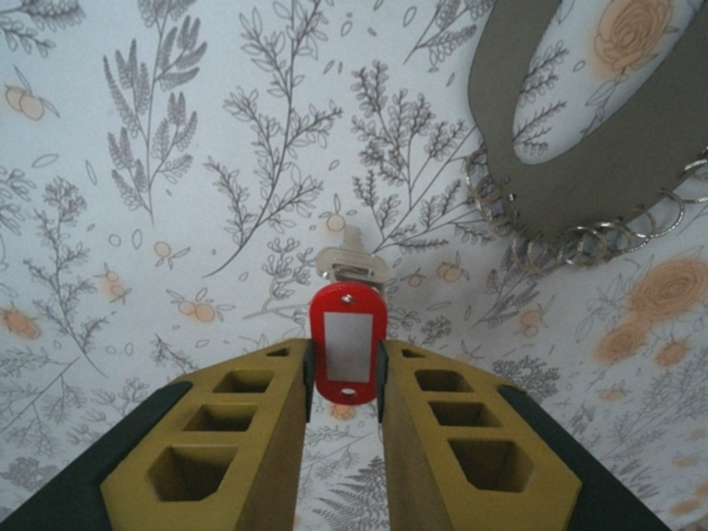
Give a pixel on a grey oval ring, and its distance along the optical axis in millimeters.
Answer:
(644, 132), 135 millimeters

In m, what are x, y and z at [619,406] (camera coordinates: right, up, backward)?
(0.193, -0.103, -0.233)

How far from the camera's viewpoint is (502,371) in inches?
8.36

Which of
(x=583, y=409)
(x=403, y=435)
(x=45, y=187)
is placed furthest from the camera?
(x=583, y=409)

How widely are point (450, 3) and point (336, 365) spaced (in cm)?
13.4

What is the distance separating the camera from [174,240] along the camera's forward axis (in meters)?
0.16

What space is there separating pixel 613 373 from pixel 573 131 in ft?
0.56

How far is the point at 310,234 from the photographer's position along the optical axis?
0.527ft

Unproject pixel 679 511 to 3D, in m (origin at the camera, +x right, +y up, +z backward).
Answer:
(0.320, -0.242, -0.315)

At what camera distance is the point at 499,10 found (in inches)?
4.46

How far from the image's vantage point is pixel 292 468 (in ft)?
0.23

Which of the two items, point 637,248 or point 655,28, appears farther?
point 637,248

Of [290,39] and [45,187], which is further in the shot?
[45,187]

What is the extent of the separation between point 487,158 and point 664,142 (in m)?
0.07

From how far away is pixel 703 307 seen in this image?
18.9cm

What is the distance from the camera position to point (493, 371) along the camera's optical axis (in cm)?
21.2

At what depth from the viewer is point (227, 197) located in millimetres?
150

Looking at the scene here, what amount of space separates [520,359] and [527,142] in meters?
0.14
